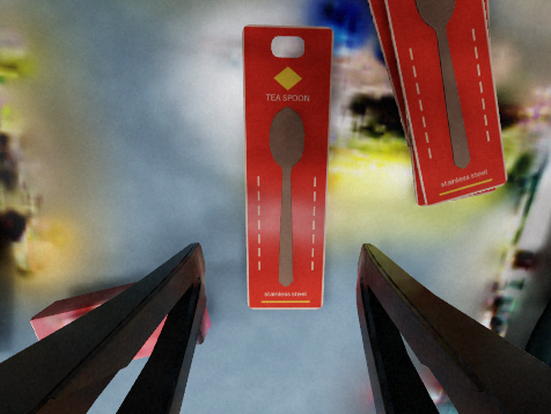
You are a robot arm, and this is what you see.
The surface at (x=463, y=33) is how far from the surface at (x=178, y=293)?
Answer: 6.3 in
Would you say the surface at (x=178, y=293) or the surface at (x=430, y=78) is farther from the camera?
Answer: the surface at (x=430, y=78)
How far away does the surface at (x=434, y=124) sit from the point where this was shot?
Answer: 4.8 in
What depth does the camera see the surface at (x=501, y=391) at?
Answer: 1.5 in
